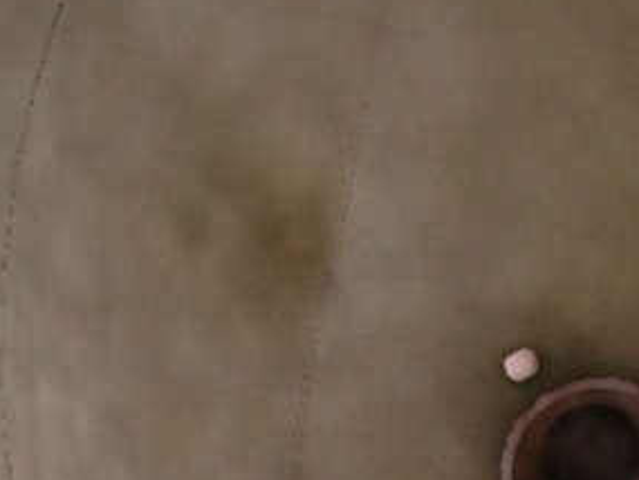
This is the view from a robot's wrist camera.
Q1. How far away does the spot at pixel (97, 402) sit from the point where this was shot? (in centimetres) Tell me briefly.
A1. Close to 33.7 centimetres.

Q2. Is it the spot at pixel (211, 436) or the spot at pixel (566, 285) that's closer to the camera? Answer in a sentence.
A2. The spot at pixel (566, 285) is in front.

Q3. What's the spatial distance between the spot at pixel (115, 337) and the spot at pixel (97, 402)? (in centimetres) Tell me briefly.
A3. Estimated: 4.9 centimetres.

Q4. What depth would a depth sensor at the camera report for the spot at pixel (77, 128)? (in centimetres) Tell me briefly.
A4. Approximately 36.7 centimetres.

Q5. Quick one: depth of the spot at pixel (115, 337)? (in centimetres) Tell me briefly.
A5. About 33.5 centimetres from the camera.

